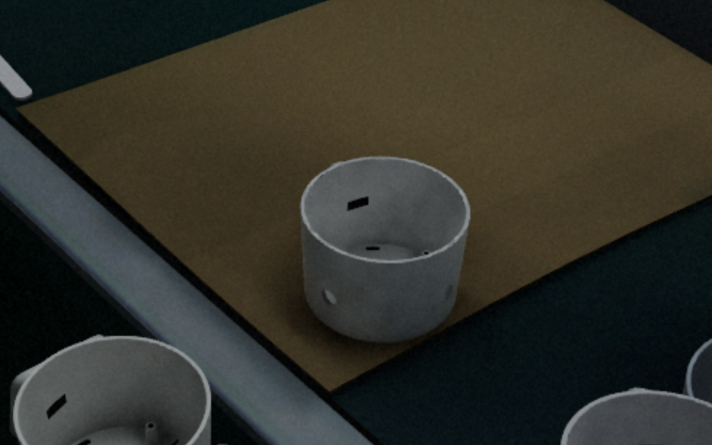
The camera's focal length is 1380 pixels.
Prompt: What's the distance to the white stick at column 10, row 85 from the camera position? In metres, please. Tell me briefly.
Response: Estimated at 0.899 meters.

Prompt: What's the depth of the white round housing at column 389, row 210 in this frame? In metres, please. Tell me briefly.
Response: About 0.768 meters from the camera.

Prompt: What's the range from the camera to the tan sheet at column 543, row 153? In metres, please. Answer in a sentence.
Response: The tan sheet at column 543, row 153 sits about 0.859 meters away.

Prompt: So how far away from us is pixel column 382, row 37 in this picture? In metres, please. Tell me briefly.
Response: Looks like 0.958 meters.

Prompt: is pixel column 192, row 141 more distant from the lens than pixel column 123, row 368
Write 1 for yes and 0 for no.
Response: 1

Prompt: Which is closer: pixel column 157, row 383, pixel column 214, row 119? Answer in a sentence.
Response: The closer one is pixel column 157, row 383.

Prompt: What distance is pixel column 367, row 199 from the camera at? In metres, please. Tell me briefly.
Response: 0.762 meters.

